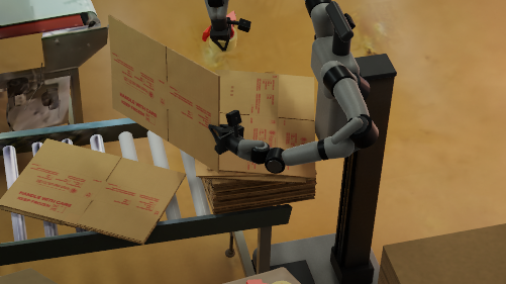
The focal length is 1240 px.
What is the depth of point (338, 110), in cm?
411.9
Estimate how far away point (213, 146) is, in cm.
393.8
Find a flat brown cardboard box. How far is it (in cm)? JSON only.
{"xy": [80, 196], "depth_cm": 418.6}
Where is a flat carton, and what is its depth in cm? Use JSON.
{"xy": [285, 180], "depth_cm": 411.3}
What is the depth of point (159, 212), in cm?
414.3
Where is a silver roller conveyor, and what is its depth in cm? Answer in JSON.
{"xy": [183, 227], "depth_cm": 415.6}
